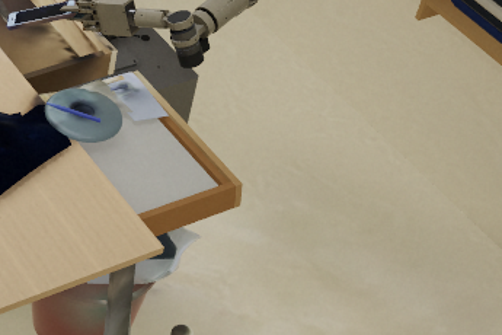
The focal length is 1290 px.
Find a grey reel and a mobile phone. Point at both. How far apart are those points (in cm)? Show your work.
Grey reel: pixel (89, 102), depth ~ 282.6 cm
Mobile phone: pixel (35, 15), depth ~ 301.5 cm
Gap in the image plane ~ 23.4 cm
Depth gap = 301.5 - 282.6 = 18.9 cm
Distance = sqrt(gap in the image plane**2 + depth gap**2) = sqrt(23.4**2 + 18.9**2) = 30.1 cm
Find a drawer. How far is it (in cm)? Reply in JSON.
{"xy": [227, 195], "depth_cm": 272.6}
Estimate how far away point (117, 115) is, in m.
2.81
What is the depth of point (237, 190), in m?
2.74
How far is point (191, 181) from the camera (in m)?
2.74
